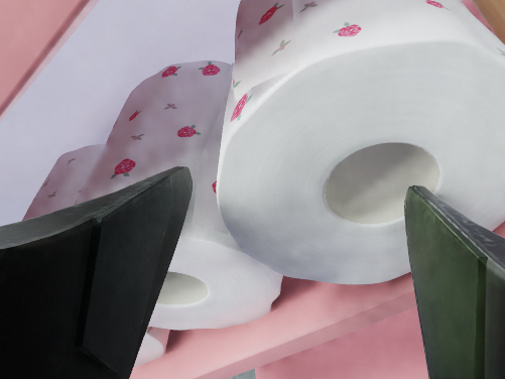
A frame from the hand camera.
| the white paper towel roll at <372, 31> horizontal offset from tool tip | right 0.02m |
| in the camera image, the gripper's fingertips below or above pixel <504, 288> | above |
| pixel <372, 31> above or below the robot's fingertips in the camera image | above |
